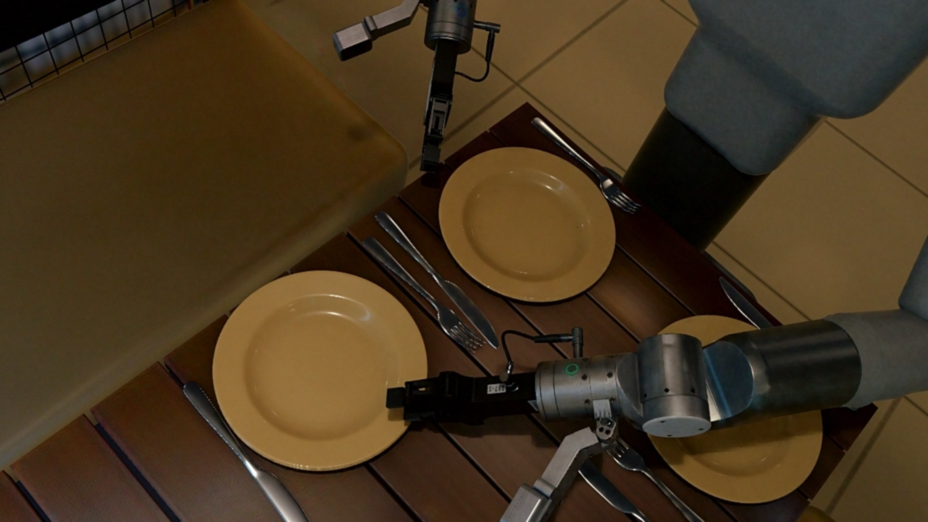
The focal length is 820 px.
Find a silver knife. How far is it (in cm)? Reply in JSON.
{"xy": [618, 499], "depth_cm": 88.7}
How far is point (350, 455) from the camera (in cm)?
83.4
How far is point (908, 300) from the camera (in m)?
0.836
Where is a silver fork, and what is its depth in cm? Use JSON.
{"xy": [630, 460], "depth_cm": 90.8}
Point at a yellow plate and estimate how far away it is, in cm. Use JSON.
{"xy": [333, 372], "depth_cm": 89.2}
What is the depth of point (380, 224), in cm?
100.3
